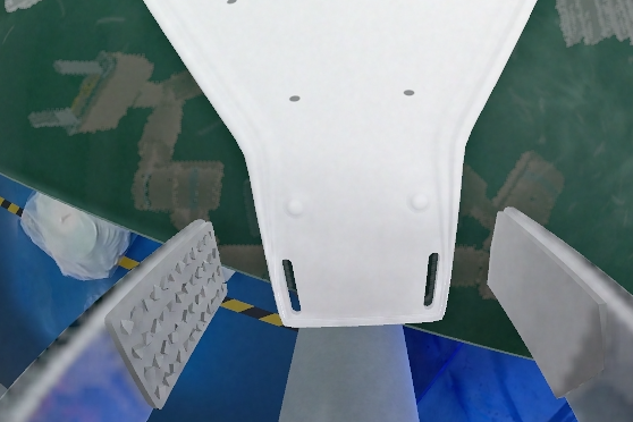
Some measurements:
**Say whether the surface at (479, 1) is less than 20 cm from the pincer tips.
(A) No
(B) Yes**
B

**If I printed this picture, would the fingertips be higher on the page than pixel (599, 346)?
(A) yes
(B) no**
A

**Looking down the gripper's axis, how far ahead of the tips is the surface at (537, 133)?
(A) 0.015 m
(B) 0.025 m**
B

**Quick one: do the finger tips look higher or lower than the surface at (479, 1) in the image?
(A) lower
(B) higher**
A

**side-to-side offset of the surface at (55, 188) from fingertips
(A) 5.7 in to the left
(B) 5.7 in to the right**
A

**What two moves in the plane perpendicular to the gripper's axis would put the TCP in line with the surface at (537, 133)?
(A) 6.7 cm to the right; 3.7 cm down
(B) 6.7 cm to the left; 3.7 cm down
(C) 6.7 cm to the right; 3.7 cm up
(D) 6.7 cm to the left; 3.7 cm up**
C

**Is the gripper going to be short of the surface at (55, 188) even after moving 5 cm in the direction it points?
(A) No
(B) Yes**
A

